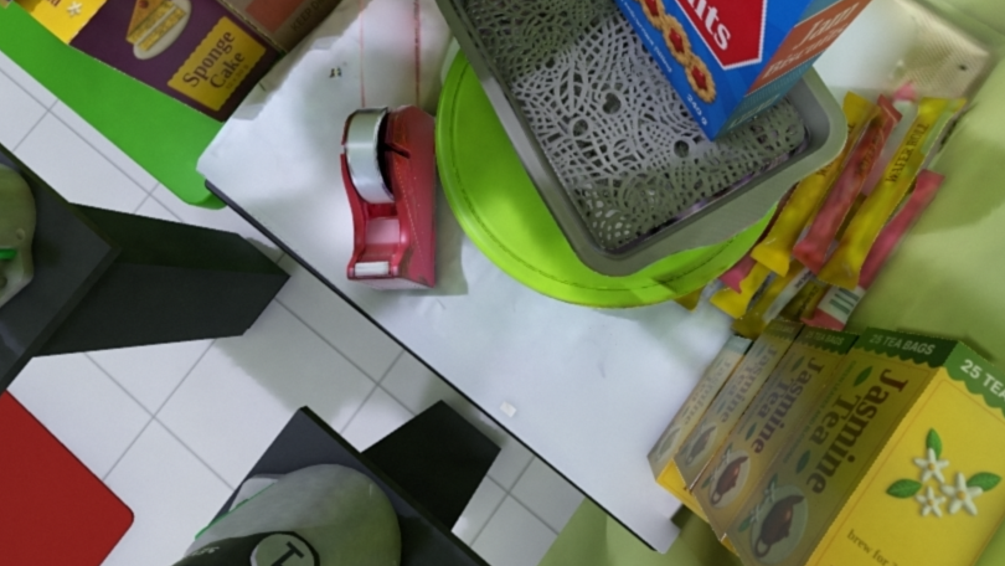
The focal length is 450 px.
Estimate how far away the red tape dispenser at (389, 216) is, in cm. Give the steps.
Physical span ~ 16.4 cm
Edge pixels: (386, 106), (391, 288)
Span in pixels = sqrt((391 - 386)**2 + (288 - 106)**2) = 182 px
Depth = focal length * physical span / span in pixels = 450 * 16.4 / 182 = 40.5 cm
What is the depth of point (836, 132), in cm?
27.9
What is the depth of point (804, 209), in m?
0.409
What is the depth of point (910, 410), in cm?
19.3
